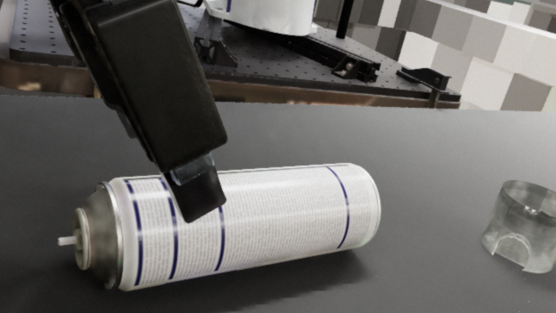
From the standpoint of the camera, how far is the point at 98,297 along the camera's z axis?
0.867 ft

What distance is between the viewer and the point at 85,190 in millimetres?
358

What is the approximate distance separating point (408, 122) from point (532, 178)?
0.570 feet

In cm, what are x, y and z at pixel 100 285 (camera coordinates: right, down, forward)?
(-9.6, 7.0, 27.2)

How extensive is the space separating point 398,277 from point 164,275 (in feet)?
0.524

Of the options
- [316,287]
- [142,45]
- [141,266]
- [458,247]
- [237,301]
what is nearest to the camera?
[142,45]

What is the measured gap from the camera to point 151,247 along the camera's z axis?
0.804 feet

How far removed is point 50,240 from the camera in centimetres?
30.0

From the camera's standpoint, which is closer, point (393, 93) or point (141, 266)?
point (141, 266)

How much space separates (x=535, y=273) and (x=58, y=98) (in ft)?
1.509

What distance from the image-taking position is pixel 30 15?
2.268 ft

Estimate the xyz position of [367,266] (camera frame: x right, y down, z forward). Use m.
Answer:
(0.061, 0.076, 0.335)

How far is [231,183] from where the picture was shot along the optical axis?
0.280 meters

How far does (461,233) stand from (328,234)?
161 mm

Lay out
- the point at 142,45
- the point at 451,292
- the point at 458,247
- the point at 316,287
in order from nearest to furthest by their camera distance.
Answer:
the point at 142,45 < the point at 316,287 < the point at 451,292 < the point at 458,247

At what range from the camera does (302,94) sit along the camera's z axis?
0.693 meters

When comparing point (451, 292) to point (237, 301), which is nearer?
point (237, 301)

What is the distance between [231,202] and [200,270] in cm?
4.0

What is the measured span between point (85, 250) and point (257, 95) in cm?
44.8

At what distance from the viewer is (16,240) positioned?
0.968 ft

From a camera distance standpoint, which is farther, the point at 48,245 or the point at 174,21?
the point at 48,245

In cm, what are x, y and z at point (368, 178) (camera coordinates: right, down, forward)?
(6.1, 1.5, 32.9)

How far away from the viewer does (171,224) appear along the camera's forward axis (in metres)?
0.251
